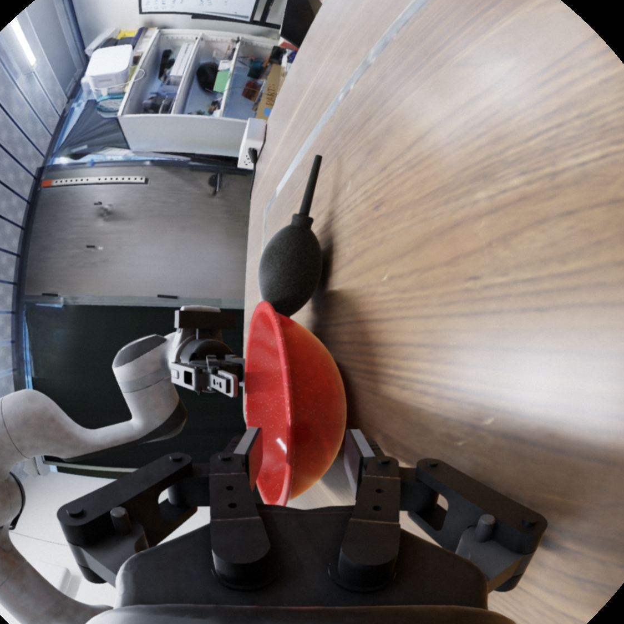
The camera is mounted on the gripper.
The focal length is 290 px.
the white box seen at 256,135 depth from viewpoint (inches) = 22.2
more distant: the point at 420,401 or the point at 284,293 = point at 284,293
the point at 72,450 range from camera (inches) = 11.8
the red bowl seen at 310,440 z-depth (inches) = 5.8
camera-to-black air blower seen at 299,252 distance (inches) = 8.5
the point at 369,402/the point at 424,281 closer to camera = point at 424,281
